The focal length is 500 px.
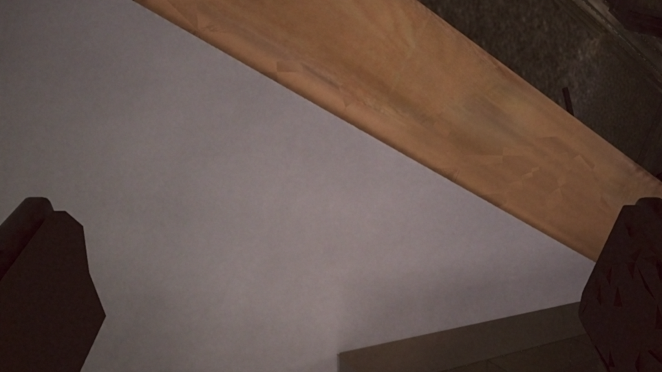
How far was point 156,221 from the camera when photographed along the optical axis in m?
0.248

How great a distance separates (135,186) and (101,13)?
81 mm

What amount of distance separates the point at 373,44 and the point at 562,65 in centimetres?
99.8

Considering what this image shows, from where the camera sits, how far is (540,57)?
112.0cm

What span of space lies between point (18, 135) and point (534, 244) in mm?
320

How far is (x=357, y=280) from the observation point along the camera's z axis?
0.298m

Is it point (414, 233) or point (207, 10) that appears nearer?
point (207, 10)

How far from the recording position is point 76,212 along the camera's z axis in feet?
0.762

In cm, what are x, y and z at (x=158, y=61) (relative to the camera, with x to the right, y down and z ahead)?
(-8.3, -6.0, 24.1)

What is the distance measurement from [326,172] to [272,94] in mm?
53

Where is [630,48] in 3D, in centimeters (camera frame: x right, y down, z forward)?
(70.7, -32.6, 118.2)

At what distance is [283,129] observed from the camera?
0.271m

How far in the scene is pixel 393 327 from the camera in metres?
0.312

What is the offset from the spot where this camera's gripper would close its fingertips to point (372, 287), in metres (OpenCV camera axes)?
(0.023, 0.049, 0.219)

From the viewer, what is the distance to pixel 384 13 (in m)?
0.311

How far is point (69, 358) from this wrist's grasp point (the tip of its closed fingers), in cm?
4.5

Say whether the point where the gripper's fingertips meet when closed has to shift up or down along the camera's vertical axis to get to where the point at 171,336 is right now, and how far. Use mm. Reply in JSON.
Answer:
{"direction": "down", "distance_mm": 64}

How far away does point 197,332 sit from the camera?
0.261m

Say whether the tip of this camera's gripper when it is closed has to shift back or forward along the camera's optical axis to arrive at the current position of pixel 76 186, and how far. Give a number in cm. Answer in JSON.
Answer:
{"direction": "forward", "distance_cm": 14.7}

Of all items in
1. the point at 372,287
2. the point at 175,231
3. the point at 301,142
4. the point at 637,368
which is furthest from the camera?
the point at 372,287

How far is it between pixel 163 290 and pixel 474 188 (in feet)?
0.714

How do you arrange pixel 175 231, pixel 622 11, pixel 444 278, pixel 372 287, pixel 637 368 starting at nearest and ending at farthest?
pixel 637 368, pixel 175 231, pixel 372 287, pixel 444 278, pixel 622 11

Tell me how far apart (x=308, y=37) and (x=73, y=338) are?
241 mm

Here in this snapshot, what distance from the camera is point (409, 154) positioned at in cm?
32.8

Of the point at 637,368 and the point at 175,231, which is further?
the point at 175,231

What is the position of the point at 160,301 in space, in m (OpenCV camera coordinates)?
(-0.086, 0.058, 0.252)

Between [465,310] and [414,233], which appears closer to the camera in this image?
[414,233]
